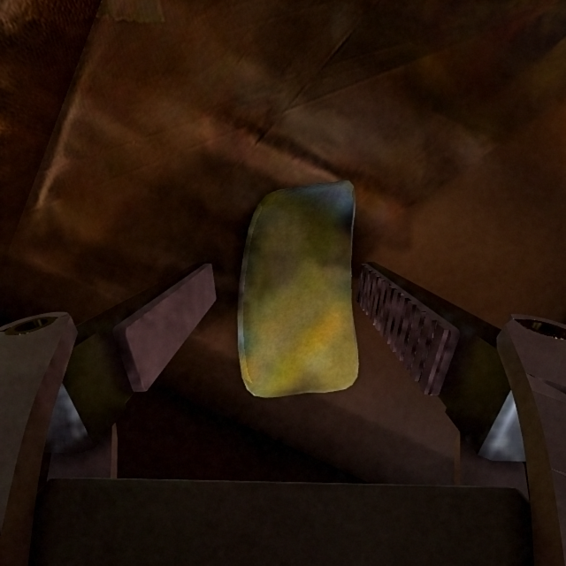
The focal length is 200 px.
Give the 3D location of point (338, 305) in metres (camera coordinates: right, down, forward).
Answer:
(0.026, 0.011, 0.095)

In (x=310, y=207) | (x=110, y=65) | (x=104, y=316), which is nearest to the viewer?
(x=104, y=316)

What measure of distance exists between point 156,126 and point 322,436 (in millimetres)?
210

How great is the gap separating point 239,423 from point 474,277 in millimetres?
167

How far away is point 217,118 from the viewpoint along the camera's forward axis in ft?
0.384

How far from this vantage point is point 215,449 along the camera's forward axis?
0.106m

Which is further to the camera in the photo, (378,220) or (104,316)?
(378,220)

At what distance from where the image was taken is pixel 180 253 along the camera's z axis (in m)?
0.122

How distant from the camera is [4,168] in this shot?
0.355 feet

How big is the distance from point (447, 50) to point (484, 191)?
3.14 inches

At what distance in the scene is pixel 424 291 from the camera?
0.206 feet

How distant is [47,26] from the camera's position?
101 mm

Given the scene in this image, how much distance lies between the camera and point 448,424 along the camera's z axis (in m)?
0.125

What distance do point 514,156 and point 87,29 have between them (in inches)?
9.87

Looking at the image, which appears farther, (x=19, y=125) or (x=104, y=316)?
(x=19, y=125)

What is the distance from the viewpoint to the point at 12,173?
11.2cm

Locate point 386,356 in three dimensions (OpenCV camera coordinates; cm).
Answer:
(6.3, 4.5, 12.3)

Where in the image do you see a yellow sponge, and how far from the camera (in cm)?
(286, 248), 9.5 cm
